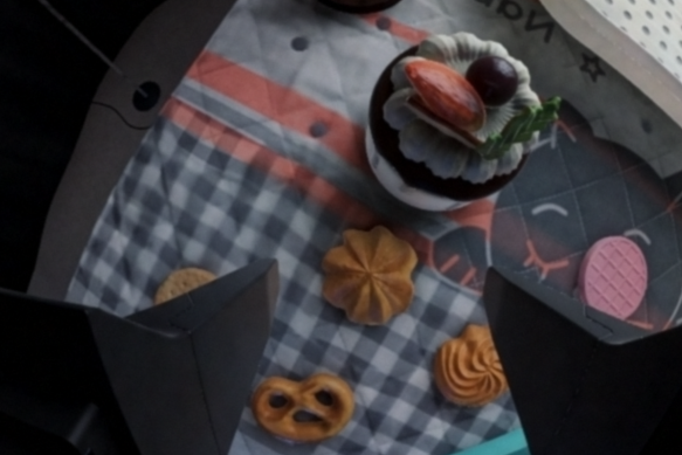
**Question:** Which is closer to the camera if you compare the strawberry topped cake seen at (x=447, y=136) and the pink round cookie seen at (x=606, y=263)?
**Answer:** The strawberry topped cake seen at (x=447, y=136) and the pink round cookie seen at (x=606, y=263) differ in depth, and the closer of them is the strawberry topped cake.

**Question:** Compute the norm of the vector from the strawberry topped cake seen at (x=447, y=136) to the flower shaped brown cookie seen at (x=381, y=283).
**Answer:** The vector from the strawberry topped cake seen at (x=447, y=136) to the flower shaped brown cookie seen at (x=381, y=283) has a length of 70 mm.

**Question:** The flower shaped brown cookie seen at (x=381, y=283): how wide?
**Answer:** Measured across, the flower shaped brown cookie seen at (x=381, y=283) comes to 39 mm.

